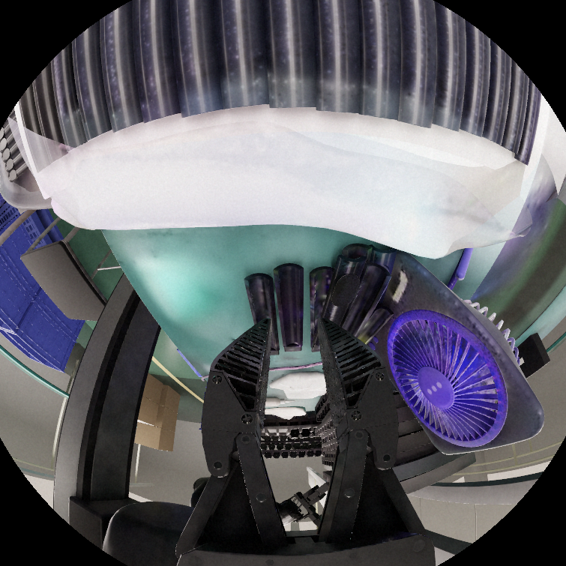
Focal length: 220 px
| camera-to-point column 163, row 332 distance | 1644 mm |
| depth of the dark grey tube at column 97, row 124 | 70 mm |
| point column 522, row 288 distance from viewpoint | 204 mm |
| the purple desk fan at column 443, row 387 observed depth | 128 mm |
